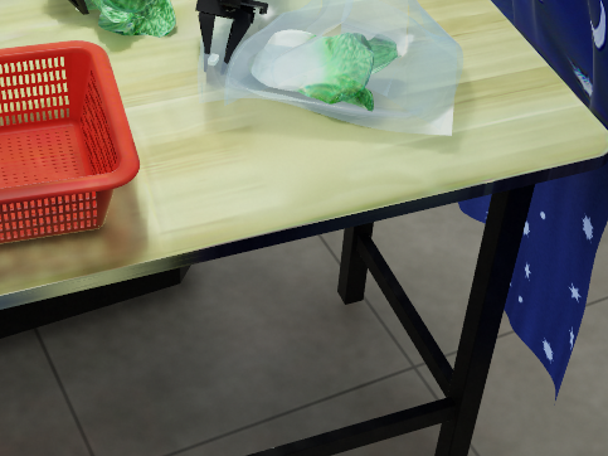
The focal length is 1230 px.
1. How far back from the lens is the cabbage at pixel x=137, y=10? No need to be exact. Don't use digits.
five feet
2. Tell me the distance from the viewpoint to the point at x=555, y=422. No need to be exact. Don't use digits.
seven feet
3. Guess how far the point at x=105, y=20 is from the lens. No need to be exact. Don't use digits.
six feet
